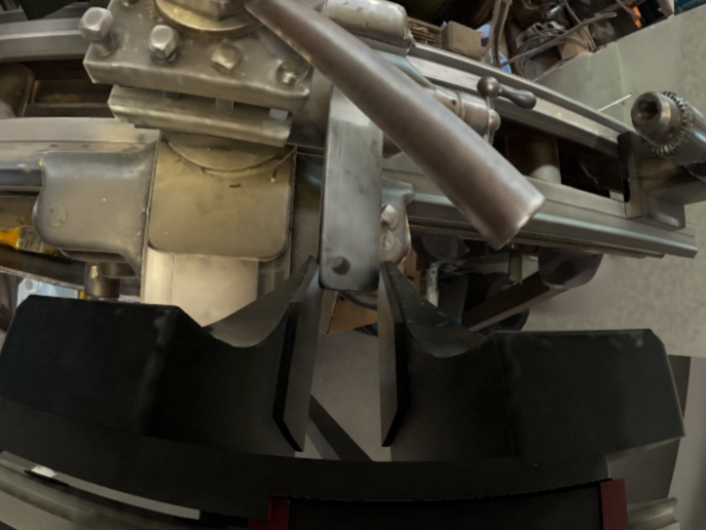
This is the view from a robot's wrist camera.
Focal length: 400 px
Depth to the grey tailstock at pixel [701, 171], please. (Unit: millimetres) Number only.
255
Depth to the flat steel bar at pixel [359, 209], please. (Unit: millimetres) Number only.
140
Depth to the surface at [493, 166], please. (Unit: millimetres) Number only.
74
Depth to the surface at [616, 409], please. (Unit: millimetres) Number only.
28
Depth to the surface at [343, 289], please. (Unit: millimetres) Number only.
135
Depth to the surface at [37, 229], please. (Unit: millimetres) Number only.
188
